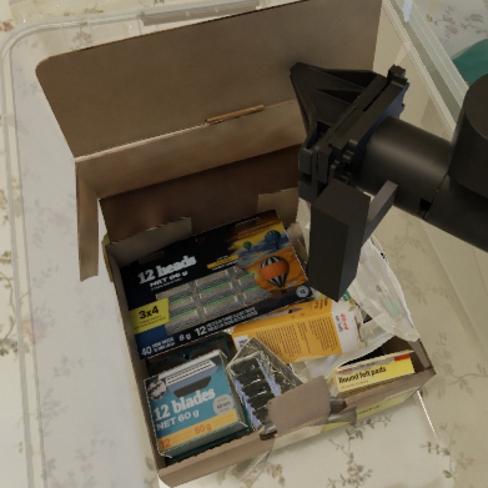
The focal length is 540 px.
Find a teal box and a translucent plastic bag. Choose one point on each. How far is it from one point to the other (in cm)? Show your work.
Teal box: pixel (180, 423), depth ≈ 54.2 cm
Translucent plastic bag: pixel (373, 283), depth ≈ 57.7 cm
Difference in the image plane ≈ 24.0 cm
Depth difference = 57.7 - 54.2 = 3.5 cm
Distance = sqrt(difference in the image plane^2 + depth difference^2) = sqrt(24.0^2 + 3.5^2) = 24.3 cm
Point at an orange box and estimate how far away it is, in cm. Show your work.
Location: (327, 321)
Opposite edges: (236, 346), (362, 319)
Size in the image = sqrt((362 - 236)^2 + (346 - 319)^2) = 129 px
Actual size ≈ 13.9 cm
Depth = focal length * actual size / size in the image = 540 * 13.9 / 129 = 58.2 cm
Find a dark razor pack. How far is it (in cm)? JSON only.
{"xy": [190, 282], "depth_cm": 62.5}
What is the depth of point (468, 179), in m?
0.313
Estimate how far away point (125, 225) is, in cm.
67.1
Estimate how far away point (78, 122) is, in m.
0.410
